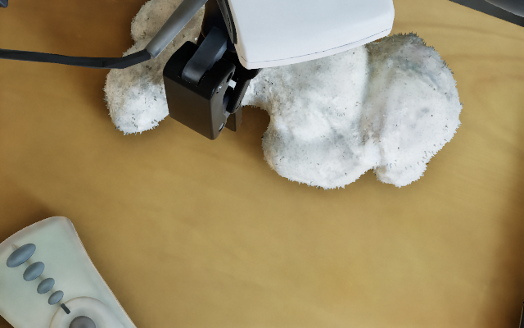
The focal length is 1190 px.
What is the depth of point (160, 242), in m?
0.67
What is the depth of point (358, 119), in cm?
64.8
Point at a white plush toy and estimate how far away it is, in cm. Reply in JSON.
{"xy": [349, 127], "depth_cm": 64.7}
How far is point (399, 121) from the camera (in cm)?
63.9
